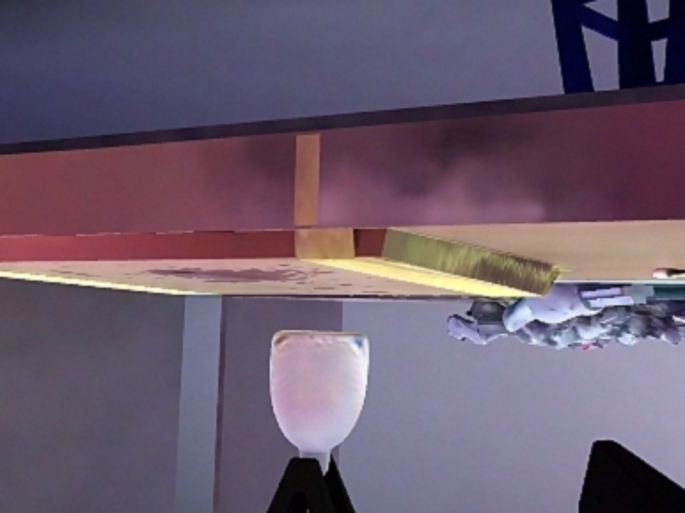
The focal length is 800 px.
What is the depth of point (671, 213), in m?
0.17
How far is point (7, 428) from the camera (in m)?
0.46
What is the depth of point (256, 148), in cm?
21.0
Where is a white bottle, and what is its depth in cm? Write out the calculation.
Position in the image: (323, 377)
Opposite edges: (319, 332), (319, 452)
Size in pixels = 452 - 332 = 120 px
Actual size ≈ 6.0 cm
Distance from the camera = focal length × actual size / size in pixels = 800 × 6.0 / 120 = 40.0 cm
